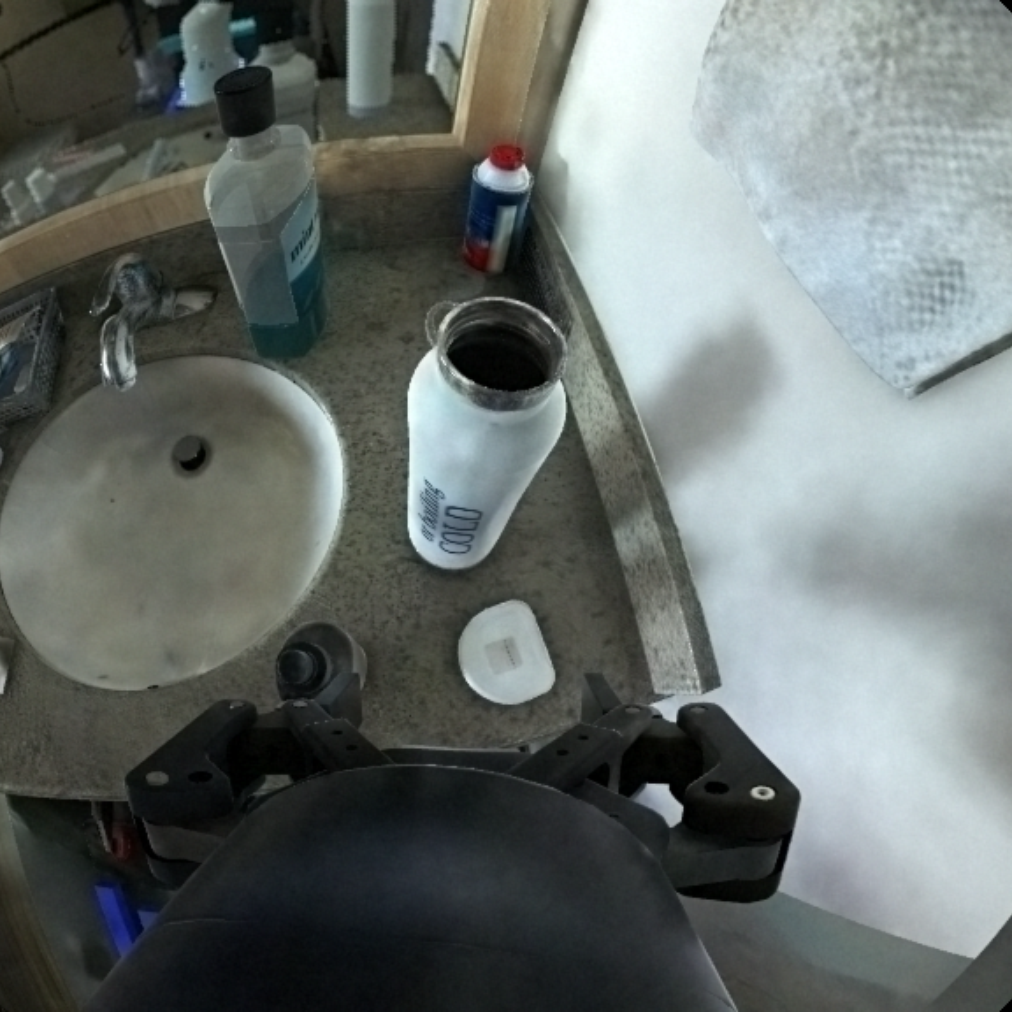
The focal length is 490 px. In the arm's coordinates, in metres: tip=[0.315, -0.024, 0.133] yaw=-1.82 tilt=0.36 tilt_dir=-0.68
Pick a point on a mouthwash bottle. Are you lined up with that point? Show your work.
Mouthwash bottle: at (257, 176)
Where the gripper would land: (443, 683)
Offset right in the image: about -0.164 m
Offset up in the image: about 0.318 m
Image right, in the arm's axes = (cos(yaw), sin(yaw)) = (cos(-1.82), sin(-1.82)) = (-0.247, -0.969)
Image up, in the arm's axes = (-sin(yaw), cos(yaw)) = (0.969, -0.247)
Move = offset right * image right + offset up * image up = -0.164 * (-0.247, -0.969) + 0.318 * (0.969, -0.247) = (0.349, 0.080) m
New position = tip + move = (0.315, -0.024) + (0.349, 0.080) = (0.664, 0.056) m
Distance to move = sqrt(0.349^2 + 0.080^2) = 0.358 m
Lined up (within 0.02 m)? 0.358 >= 0.02, so no
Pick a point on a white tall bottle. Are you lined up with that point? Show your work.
White tall bottle: at (515, 366)
Where the gripper would land: (443, 683)
Offset right in the image: about 0.019 m
Offset up in the image: about 0.153 m
Image right, in the arm's axes = (cos(yaw), sin(yaw)) = (cos(-1.82), sin(-1.82)) = (-0.247, -0.969)
Image up, in the arm's axes = (-sin(yaw), cos(yaw)) = (0.969, -0.247)
Move = offset right * image right + offset up * image up = 0.019 * (-0.247, -0.969) + 0.153 * (0.969, -0.247) = (0.144, -0.056) m
New position = tip + move = (0.315, -0.024) + (0.144, -0.056) = (0.459, -0.080) m
Distance to move = sqrt(0.144^2 + (-0.056)^2) = 0.155 m
Lined up (within 0.02 m)? 0.155 >= 0.02, so no
